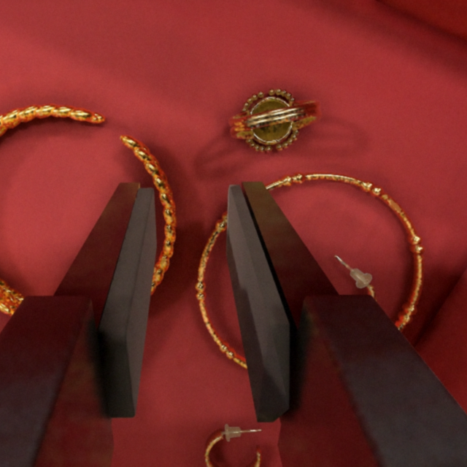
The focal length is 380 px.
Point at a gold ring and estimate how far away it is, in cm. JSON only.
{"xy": [271, 120], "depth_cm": 7.3}
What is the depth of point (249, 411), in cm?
11.9
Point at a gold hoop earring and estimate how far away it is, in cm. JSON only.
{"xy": [360, 276], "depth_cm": 10.1}
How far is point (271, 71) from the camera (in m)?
0.091
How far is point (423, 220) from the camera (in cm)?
10.0
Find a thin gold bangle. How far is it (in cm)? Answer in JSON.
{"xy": [414, 244], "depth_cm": 9.8}
